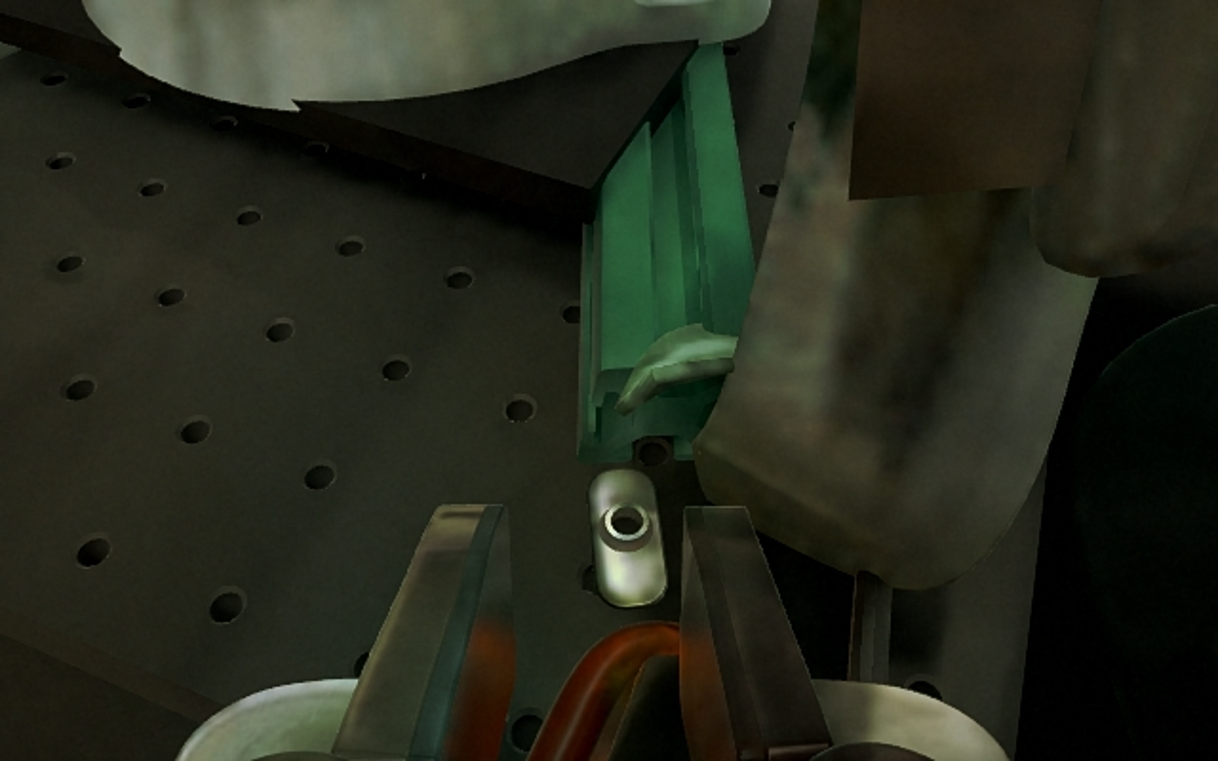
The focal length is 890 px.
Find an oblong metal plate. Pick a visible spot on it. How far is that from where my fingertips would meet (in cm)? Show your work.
Where the fingertips would meet: pixel (591, 584), depth ≈ 9.5 cm
Oblong metal plate: pixel (634, 586), depth ≈ 13.6 cm
Ahead = object depth − fingertip depth = 13.6 − 9.5 = 4.1 cm
Right of the fingertips ≈ 0.6 cm
Down from the fingertips ≈ 1.0 cm
Straight-line distance = √(ahead² + right² + down²) = √(4.1² + 0.6² + 1.0²) = 4.3 cm
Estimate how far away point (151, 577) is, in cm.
13.9
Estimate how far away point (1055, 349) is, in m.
0.097
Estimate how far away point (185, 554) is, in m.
0.141
